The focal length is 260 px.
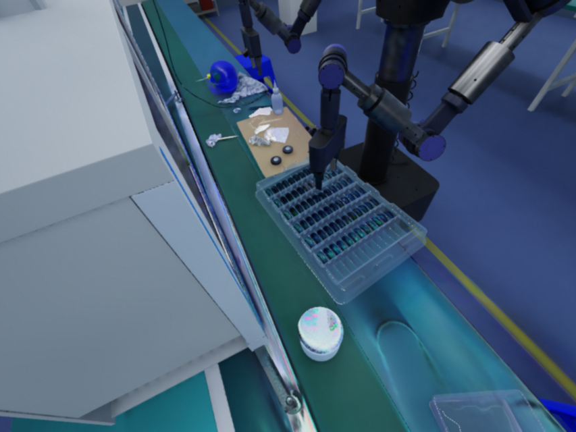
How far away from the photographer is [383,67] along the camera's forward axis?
1062 mm

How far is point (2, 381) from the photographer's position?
1.046ft

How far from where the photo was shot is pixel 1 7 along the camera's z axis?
0.52m

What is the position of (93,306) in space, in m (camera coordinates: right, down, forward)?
(-0.223, 0.104, 0.301)

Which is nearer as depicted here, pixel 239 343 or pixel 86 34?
pixel 86 34

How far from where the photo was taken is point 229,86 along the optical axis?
1402 mm

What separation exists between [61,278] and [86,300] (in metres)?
0.04

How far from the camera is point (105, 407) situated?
534 mm

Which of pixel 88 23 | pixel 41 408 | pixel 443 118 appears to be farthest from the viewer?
pixel 443 118

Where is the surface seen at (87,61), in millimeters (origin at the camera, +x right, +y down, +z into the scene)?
(-257, -198, 335)

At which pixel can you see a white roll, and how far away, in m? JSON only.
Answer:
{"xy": [322, 328], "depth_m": 0.561}

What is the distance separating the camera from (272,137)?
1123 mm

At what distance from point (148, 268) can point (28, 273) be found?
0.10m

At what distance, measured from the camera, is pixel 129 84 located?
0.28m

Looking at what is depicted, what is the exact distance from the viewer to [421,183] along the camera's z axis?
148.8 cm

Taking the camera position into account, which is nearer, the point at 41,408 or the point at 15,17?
the point at 41,408

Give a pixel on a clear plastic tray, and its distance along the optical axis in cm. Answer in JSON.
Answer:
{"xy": [383, 244], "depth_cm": 74.4}

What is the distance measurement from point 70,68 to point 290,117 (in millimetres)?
981

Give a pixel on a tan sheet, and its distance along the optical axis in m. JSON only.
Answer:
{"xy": [288, 119], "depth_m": 1.208}

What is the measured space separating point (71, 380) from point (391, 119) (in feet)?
2.56
